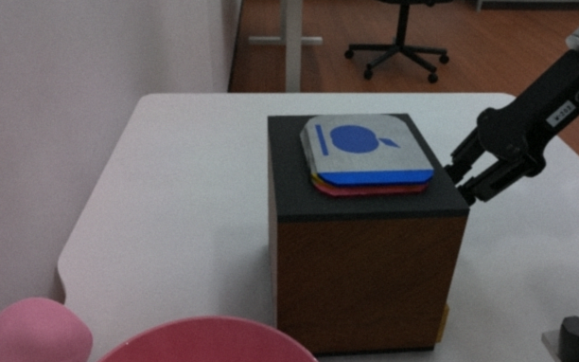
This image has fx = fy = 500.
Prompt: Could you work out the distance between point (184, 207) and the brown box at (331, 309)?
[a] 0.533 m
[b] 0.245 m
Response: [b] 0.245 m

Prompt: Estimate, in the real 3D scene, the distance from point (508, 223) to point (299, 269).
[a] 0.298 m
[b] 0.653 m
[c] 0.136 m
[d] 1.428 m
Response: [a] 0.298 m

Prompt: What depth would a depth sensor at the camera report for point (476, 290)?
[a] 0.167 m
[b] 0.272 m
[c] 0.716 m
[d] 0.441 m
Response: [d] 0.441 m

